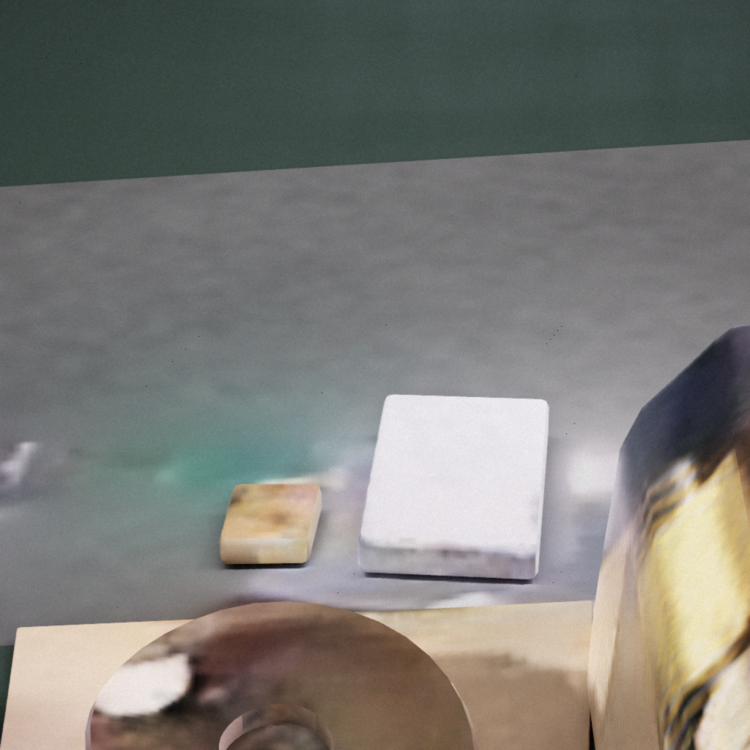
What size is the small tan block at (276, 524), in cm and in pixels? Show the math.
Physical span ≈ 2.3 cm
Edge pixels: (223, 524), (317, 524)
Apparent span = 317 - 223 = 94 px
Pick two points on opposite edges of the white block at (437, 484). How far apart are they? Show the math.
Physical span ≈ 4.2 cm
Edge pixels: (368, 482), (544, 489)
Apparent span = sqrt((544 - 368)^2 + (489 - 482)^2) = 176 px
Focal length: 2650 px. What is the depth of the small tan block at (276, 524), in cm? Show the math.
Depth = focal length * physical span / apparent span = 2650 * 2.3 / 94 = 64.8 cm
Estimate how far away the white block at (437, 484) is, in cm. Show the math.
Depth = focal length * physical span / apparent span = 2650 * 4.2 / 176 = 63.2 cm
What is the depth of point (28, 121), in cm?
82.9
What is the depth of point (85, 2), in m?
0.905
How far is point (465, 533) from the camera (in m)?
0.615
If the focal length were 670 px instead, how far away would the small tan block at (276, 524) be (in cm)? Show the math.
Depth = focal length * physical span / apparent span = 670 * 2.3 / 94 = 16.4 cm
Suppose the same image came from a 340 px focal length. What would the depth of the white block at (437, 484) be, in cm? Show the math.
Depth = focal length * physical span / apparent span = 340 * 4.2 / 176 = 8.1 cm
